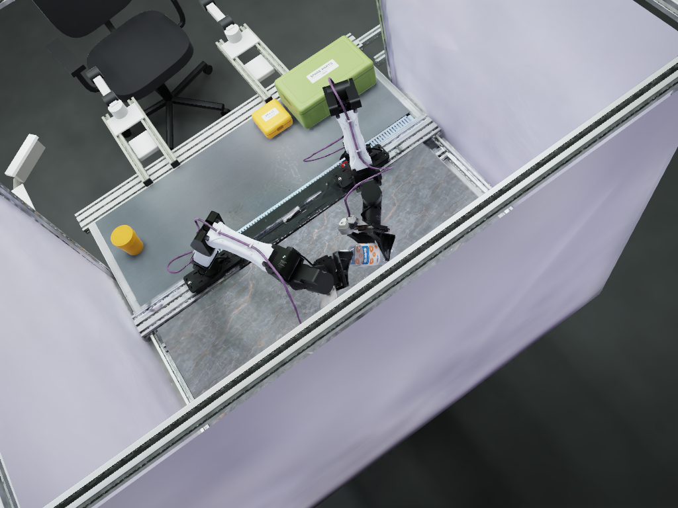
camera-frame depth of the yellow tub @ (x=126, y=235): 2.03 m
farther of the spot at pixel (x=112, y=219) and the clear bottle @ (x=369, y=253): The spot at pixel (x=112, y=219)
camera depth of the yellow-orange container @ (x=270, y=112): 2.20 m
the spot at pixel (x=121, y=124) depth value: 2.33 m
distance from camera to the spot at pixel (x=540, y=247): 1.11 m
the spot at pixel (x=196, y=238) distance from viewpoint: 1.55 m
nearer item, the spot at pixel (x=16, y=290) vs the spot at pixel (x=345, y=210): The spot at pixel (x=16, y=290)
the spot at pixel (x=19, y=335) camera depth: 1.18 m
